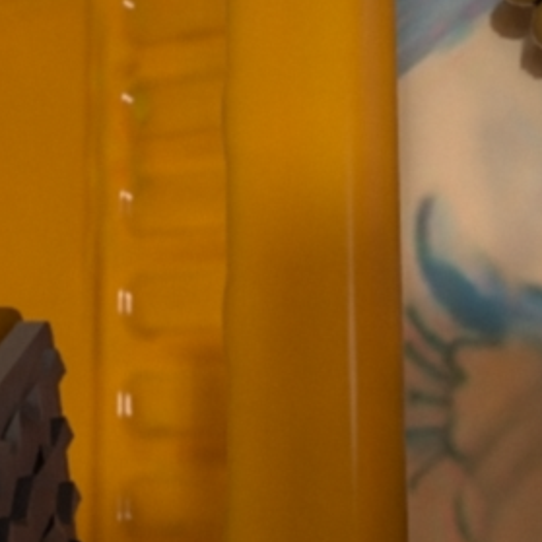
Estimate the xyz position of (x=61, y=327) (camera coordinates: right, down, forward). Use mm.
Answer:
(-33, 9, 143)

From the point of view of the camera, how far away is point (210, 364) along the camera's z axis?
13.0cm

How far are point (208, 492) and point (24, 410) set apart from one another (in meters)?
0.074

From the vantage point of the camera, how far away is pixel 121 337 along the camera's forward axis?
13.7 cm

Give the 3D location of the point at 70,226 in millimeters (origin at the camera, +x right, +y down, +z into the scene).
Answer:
(-31, -7, 144)

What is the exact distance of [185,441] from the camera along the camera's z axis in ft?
0.428

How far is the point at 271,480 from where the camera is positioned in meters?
0.060

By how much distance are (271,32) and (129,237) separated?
79mm

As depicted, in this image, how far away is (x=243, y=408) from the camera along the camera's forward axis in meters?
0.061

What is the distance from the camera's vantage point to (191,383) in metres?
0.132

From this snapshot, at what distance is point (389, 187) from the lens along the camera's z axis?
6.1cm

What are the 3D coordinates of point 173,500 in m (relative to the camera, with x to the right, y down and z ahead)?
(-0.014, 0.033, 0.132)

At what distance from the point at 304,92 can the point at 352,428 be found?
0.075 feet

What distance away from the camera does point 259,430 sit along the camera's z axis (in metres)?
0.060

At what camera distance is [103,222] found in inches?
5.50
